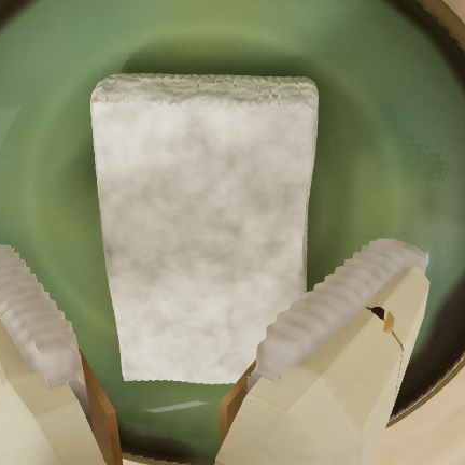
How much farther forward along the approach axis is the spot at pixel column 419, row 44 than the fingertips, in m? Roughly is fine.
about 0.02 m
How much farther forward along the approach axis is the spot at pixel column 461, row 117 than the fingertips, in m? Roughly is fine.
about 0.02 m
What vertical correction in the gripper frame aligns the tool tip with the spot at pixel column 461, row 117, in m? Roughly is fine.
up: 0.04 m
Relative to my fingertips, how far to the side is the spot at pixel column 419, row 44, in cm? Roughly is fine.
right: 7 cm
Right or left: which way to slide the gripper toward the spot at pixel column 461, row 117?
right
